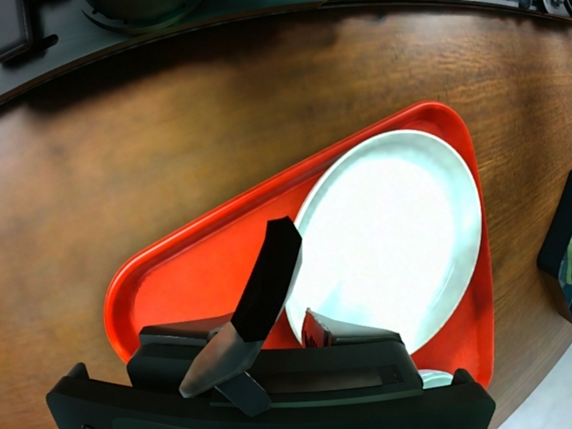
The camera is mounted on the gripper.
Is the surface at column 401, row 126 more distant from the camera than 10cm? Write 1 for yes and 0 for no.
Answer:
1
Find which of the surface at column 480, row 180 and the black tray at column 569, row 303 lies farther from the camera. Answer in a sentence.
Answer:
The black tray at column 569, row 303 is the farther one.
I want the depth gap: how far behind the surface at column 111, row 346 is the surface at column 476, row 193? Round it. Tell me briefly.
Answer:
By about 6cm.
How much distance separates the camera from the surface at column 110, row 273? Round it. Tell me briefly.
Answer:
Approximately 18cm.
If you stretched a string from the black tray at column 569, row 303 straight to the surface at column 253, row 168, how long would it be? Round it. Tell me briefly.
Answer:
I'd say 65cm.
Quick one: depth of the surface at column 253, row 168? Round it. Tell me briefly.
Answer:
Roughly 20cm.
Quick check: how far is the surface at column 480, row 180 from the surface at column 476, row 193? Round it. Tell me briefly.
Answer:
Looks like 5cm.
